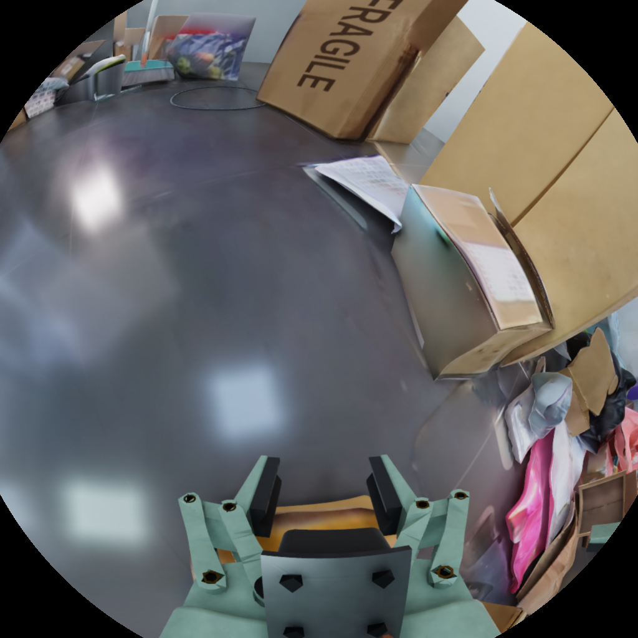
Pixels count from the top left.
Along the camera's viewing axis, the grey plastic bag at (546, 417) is 10.0 inches out.
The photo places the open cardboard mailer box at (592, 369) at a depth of 12.0 inches.
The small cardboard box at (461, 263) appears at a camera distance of 9.6 inches.
